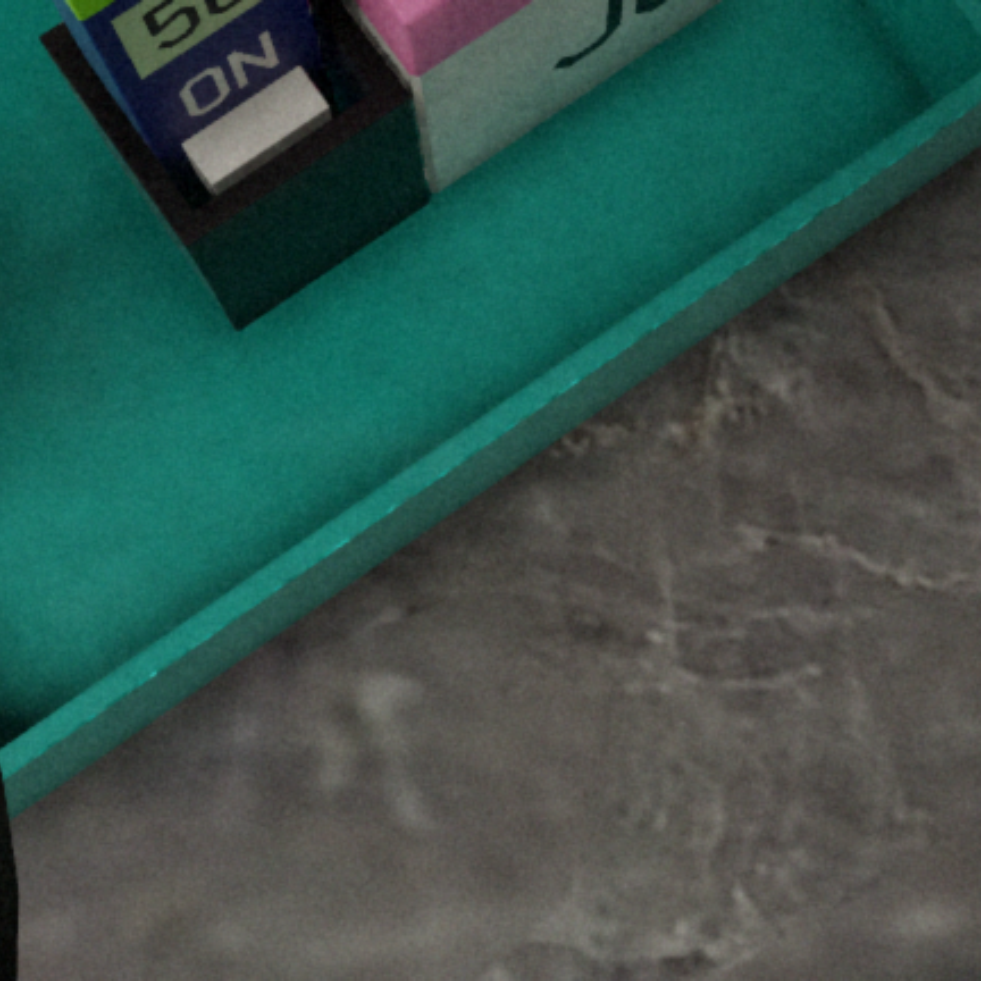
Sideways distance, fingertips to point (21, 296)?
6.5 centimeters to the left
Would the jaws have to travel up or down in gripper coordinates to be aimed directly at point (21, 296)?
down
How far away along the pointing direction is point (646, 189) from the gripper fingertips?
about 18.3 centimeters
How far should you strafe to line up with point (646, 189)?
1.5 centimeters to the right
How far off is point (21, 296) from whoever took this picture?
about 24.4 centimeters
